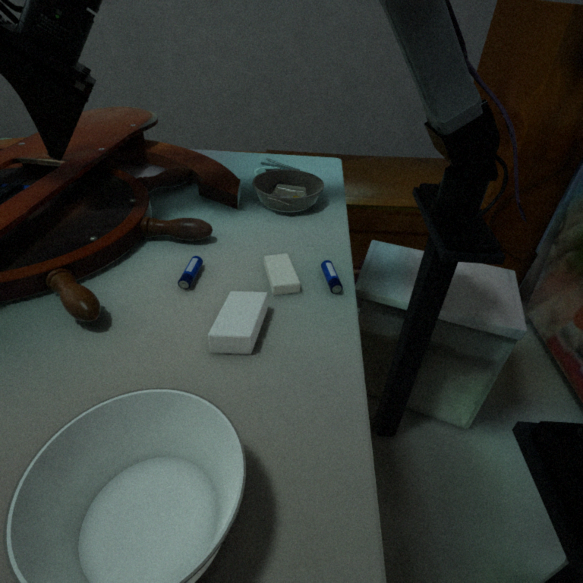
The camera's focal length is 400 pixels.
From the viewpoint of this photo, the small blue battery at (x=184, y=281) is 43.3 centimetres away.
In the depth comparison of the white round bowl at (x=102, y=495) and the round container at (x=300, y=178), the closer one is the white round bowl.
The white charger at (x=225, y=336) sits 35.4 centimetres from the camera.
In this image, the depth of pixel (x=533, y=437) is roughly 30.4 centimetres.
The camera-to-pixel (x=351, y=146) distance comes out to 164.7 centimetres.
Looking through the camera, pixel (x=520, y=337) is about 74.2 centimetres away.
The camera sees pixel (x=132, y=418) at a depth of 26.8 centimetres.
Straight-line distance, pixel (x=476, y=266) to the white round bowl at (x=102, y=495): 85.6 centimetres.
